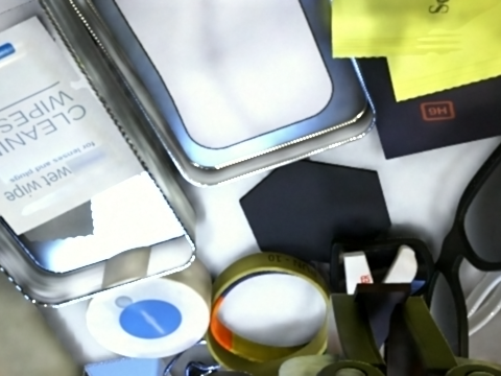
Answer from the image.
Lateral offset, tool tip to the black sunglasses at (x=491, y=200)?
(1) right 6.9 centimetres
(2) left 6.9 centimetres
1
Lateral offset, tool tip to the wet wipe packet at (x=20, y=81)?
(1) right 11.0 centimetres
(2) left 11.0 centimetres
2
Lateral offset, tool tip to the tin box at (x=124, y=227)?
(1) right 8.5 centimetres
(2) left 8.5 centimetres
2
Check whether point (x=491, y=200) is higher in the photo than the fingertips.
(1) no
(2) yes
2
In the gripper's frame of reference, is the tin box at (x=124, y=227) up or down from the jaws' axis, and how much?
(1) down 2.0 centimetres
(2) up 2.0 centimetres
1
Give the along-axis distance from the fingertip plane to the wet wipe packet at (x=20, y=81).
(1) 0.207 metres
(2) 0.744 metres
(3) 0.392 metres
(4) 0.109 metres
4
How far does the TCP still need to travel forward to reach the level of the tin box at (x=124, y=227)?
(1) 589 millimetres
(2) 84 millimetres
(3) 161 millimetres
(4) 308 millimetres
3
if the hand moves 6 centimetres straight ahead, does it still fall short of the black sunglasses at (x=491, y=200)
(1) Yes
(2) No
1
